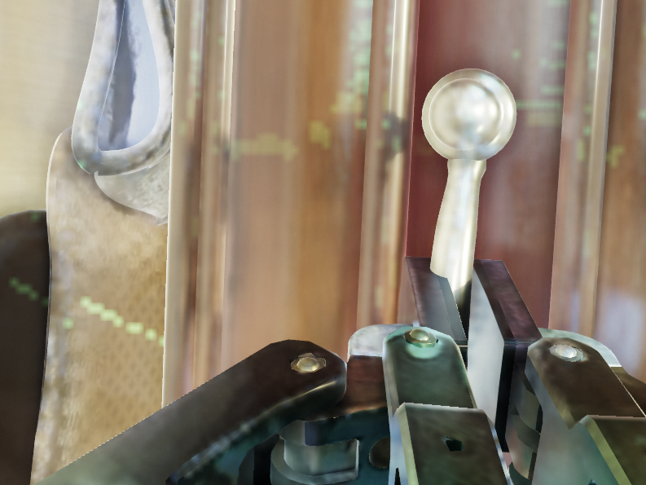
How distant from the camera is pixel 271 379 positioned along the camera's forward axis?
111 millimetres

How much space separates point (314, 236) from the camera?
0.604 ft

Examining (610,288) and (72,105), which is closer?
(610,288)

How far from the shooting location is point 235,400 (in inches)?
4.18

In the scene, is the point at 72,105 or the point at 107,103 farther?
the point at 72,105

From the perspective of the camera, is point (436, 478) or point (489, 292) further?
point (489, 292)

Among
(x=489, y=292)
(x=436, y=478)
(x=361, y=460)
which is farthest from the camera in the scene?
(x=489, y=292)

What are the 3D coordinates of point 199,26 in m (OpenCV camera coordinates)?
(-0.030, -0.052, 0.192)

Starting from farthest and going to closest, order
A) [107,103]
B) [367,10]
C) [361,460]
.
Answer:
1. [107,103]
2. [367,10]
3. [361,460]

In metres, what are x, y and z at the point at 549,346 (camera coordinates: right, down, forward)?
(0.035, 0.016, 0.124)

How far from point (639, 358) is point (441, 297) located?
0.047 meters

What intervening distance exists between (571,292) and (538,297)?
0.013 m

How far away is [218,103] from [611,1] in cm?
8.9

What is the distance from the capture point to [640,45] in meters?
0.157

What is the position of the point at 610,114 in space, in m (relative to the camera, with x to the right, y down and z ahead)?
(0.058, -0.026, 0.161)

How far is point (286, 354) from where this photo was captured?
118 millimetres

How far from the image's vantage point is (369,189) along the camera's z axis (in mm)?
179

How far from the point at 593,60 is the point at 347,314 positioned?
0.076 m

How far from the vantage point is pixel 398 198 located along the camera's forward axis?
17.9 cm

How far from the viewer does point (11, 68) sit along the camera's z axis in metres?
0.303

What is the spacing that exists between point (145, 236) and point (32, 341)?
0.071m

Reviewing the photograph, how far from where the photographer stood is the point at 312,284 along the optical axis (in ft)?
0.607
